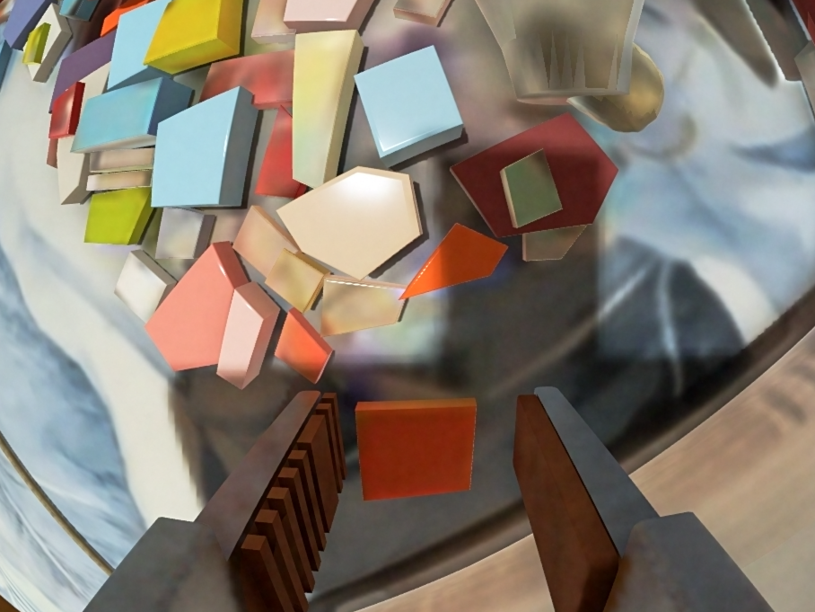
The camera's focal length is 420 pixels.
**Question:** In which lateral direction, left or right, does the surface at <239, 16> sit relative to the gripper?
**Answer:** Left

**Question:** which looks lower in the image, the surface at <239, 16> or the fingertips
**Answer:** The fingertips

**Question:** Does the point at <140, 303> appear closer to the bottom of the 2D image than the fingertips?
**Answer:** No

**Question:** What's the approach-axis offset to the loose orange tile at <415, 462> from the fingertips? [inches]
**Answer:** ~0.2 inches

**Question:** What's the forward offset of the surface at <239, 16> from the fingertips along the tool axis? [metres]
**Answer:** ~0.008 metres

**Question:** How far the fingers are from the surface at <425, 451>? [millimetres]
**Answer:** ~9 millimetres

